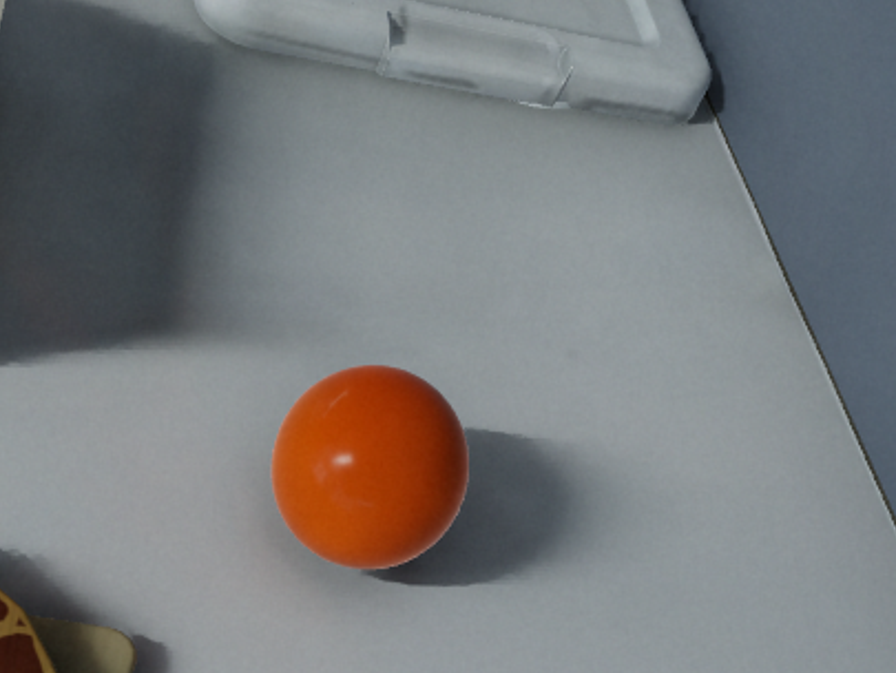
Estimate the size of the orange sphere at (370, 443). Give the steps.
Real size ≈ 5.1 cm
Opposite edges: (370, 365), (370, 568)
Apparent size = 568 - 365 = 203 px
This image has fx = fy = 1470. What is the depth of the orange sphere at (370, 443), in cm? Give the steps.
Distance from the camera = focal length · real size / apparent size = 1470 · 5.1 / 203 = 36.9 cm
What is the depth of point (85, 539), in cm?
37.0
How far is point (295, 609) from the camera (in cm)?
37.6
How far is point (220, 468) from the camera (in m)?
0.40
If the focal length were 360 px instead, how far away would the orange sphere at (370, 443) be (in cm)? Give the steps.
Distance from the camera = focal length · real size / apparent size = 360 · 5.1 / 203 = 9.0 cm
